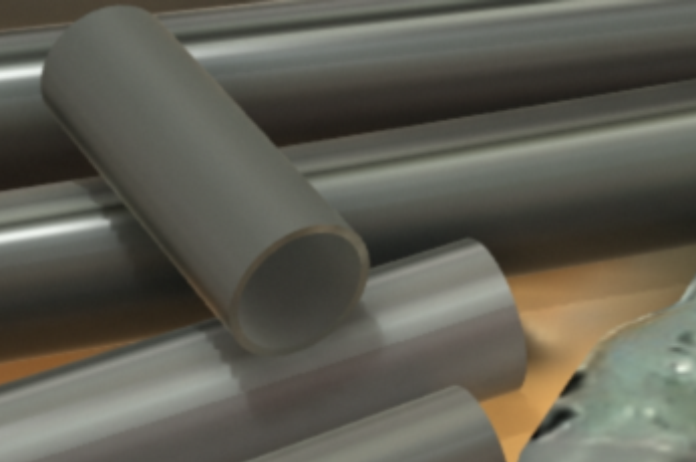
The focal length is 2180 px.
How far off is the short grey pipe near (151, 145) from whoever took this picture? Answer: 40.4 centimetres
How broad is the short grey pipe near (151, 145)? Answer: 2.8 centimetres
